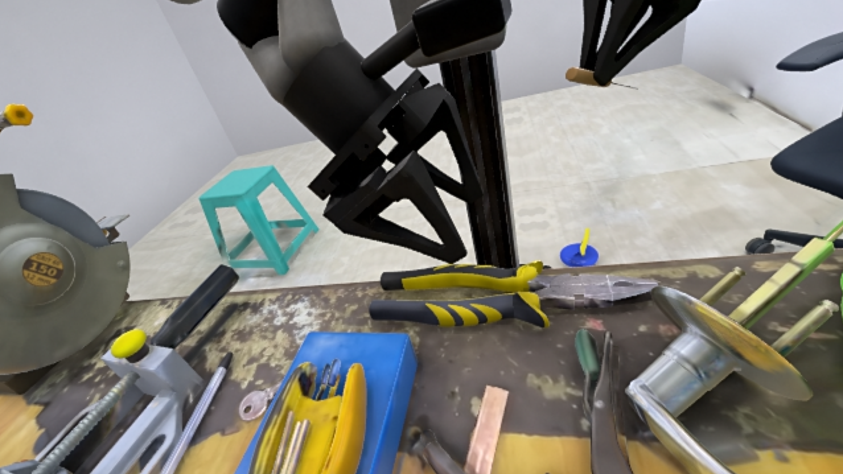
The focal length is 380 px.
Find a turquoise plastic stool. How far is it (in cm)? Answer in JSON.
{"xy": [230, 186], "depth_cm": 184.9}
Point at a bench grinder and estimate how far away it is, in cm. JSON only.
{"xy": [48, 283], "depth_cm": 33.5}
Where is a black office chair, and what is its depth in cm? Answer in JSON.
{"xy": [841, 151], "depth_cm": 79.0}
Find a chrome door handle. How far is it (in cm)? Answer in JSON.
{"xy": [656, 388], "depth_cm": 18.9}
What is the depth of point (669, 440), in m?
0.179
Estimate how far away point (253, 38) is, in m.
0.243
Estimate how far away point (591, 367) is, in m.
0.220
